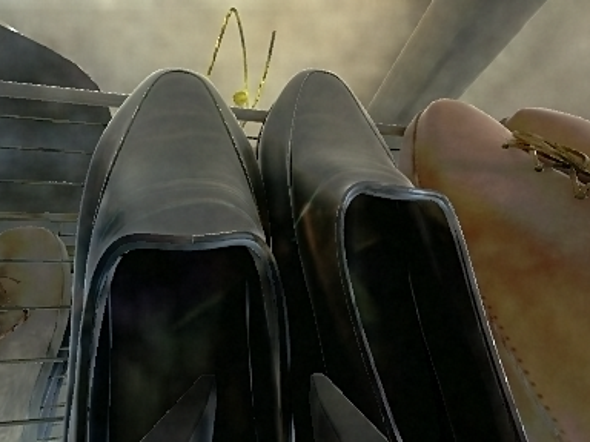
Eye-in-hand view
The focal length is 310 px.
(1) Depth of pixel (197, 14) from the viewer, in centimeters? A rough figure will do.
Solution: 42 centimeters from the camera.
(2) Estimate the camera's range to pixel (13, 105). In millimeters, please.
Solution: It's 314 millimeters away.
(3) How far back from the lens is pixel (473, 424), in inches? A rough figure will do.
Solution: Pixel (473, 424) sits about 5 inches away.
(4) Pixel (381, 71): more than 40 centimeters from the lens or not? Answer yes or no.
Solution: yes
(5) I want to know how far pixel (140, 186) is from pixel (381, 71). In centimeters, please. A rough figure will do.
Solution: My estimate is 56 centimeters.
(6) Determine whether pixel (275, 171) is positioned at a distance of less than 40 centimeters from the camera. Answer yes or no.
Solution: yes
